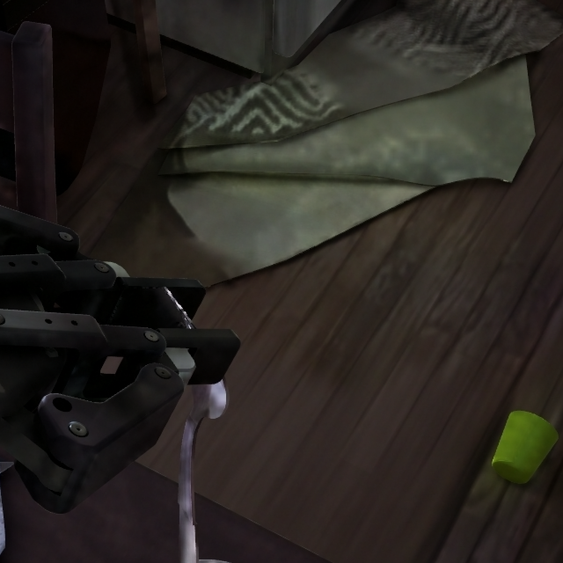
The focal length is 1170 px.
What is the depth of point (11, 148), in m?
1.14
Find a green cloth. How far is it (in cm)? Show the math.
Position in the image: (379, 74)
Endpoints: (119, 208), (526, 66)
Size in the image = √((526 - 119)² + (208 - 66)²) = 431 px
Real size ≈ 84.7 cm
Depth = focal length · real size / size in the image = 1170 · 84.7 / 431 = 229.9 cm
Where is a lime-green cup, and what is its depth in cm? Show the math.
Position in the image: (519, 433)
Endpoints: (507, 479), (539, 416)
Size in the image = √((539 - 507)² + (479 - 416)²) = 71 px
Real size ≈ 10.3 cm
Depth = focal length · real size / size in the image = 1170 · 10.3 / 71 = 169.7 cm
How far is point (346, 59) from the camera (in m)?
2.29
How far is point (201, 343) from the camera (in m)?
0.40
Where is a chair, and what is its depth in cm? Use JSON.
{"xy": [152, 58], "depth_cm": 216.0}
